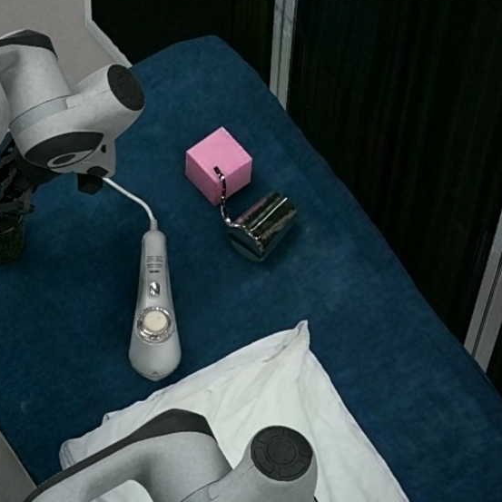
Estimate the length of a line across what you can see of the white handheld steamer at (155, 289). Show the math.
True span ~ 24.1 cm
Opposite edges: (155, 219), (155, 381)
Span in pixels = 381 - 219 = 162 px
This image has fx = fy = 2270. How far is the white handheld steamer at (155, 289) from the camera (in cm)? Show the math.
Distance from the camera = focal length * true span / span in pixels = 2270 * 24.1 / 162 = 337.7 cm
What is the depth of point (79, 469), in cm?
247.1
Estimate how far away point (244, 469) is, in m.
2.487
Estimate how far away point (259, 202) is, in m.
3.303
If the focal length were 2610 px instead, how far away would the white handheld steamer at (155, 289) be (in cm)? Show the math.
Distance from the camera = focal length * true span / span in pixels = 2610 * 24.1 / 162 = 388.3 cm
